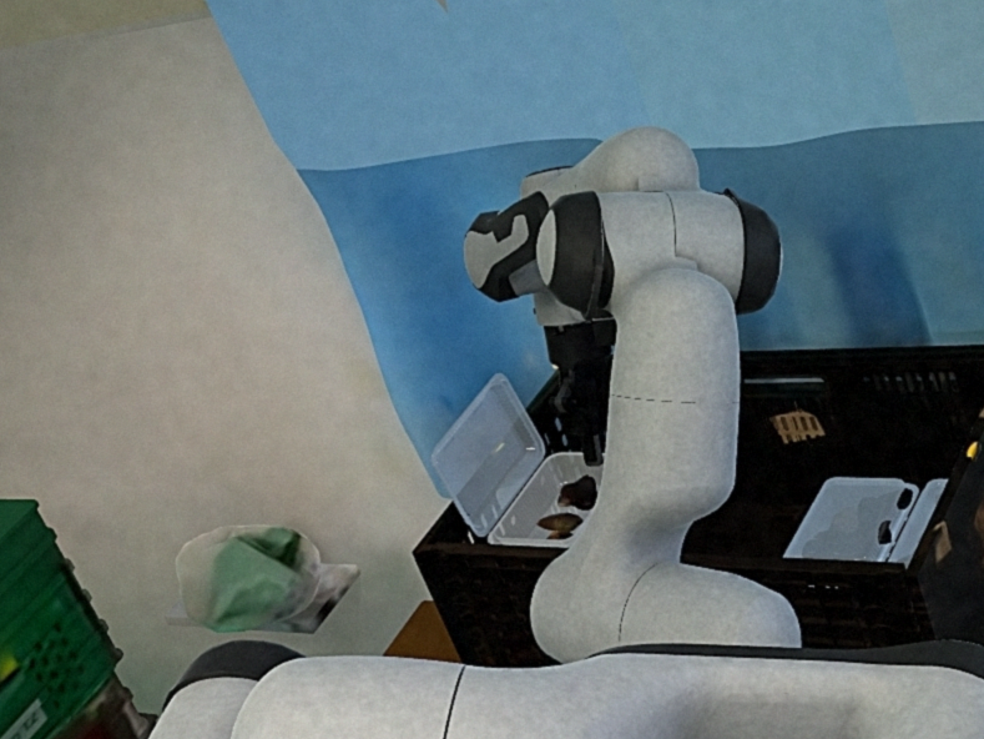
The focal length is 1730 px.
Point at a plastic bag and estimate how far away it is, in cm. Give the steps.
Position in the image: (251, 596)
Edge pixels: (179, 588), (320, 564)
Size in the image = √((320 - 179)² + (588 - 564)²) = 143 px
Real size ≈ 23.4 cm
Distance = focal length × real size / size in the image = 1730 × 23.4 / 143 = 283.1 cm
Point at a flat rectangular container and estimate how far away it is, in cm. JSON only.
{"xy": [852, 511], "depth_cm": 200.2}
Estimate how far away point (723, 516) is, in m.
2.166
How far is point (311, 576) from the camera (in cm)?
280.5
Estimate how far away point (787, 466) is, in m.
2.119
